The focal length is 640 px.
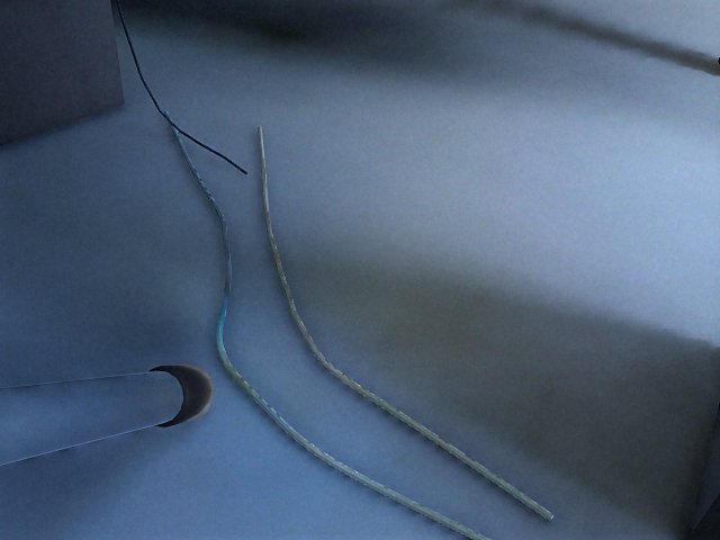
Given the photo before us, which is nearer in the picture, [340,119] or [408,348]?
[408,348]

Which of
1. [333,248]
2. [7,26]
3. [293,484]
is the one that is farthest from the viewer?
[7,26]

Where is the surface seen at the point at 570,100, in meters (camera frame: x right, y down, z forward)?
(0.212, -0.170, 0.640)

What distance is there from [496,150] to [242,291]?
10.86 inches

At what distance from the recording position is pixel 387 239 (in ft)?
1.338

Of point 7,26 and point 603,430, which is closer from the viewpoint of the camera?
point 603,430

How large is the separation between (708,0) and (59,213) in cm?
113.1

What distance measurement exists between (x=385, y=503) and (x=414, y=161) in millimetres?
306

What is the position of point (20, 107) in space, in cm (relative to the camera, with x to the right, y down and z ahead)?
(-24.5, -11.7, 46.1)

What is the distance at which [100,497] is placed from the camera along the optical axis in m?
0.245

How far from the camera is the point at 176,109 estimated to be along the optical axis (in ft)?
1.777

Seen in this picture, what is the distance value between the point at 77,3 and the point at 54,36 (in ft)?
0.098

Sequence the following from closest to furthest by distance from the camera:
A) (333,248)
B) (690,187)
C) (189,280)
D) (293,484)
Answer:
(293,484)
(189,280)
(333,248)
(690,187)

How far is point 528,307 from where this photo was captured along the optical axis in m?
0.363

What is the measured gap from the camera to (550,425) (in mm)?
293

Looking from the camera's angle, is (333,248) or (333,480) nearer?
(333,480)

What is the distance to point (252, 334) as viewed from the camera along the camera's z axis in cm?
32.5

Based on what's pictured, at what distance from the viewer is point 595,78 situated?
70.4 cm

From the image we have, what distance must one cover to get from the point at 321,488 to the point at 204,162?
0.947ft

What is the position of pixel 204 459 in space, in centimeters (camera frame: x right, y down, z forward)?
(-6.4, 7.8, 26.3)

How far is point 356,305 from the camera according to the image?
0.351 m

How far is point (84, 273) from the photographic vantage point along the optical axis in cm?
35.3

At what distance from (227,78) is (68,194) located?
0.796 feet
